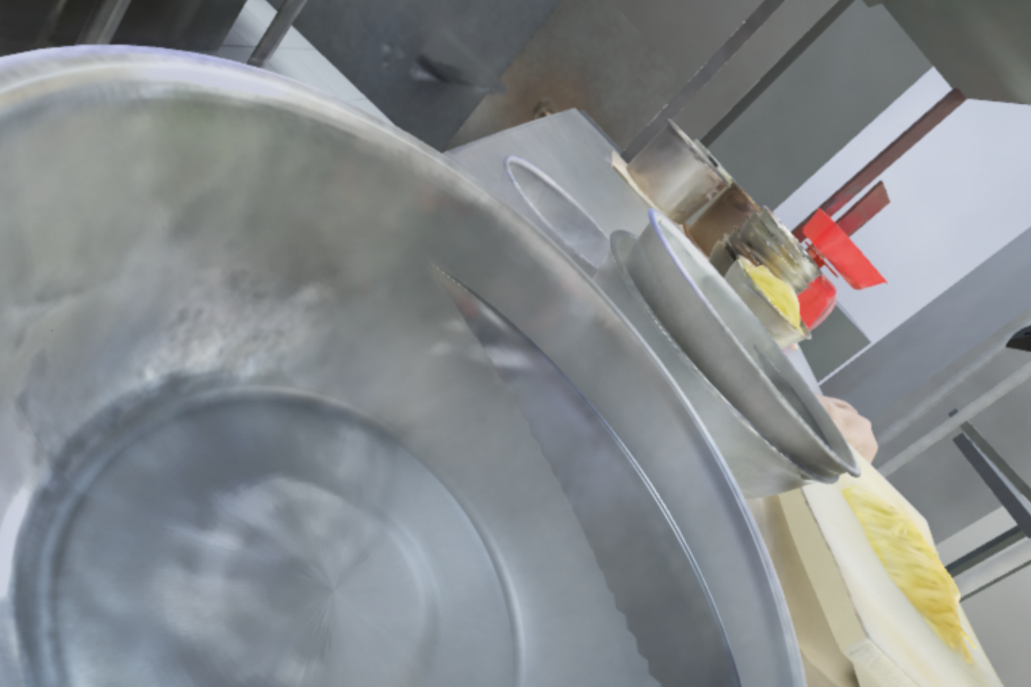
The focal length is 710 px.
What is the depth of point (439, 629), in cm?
22.1
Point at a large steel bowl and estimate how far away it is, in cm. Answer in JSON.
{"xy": [720, 350], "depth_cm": 39.5}
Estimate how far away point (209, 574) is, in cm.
18.2
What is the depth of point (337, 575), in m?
0.21
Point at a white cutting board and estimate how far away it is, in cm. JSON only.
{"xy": [947, 684], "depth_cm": 50.8}
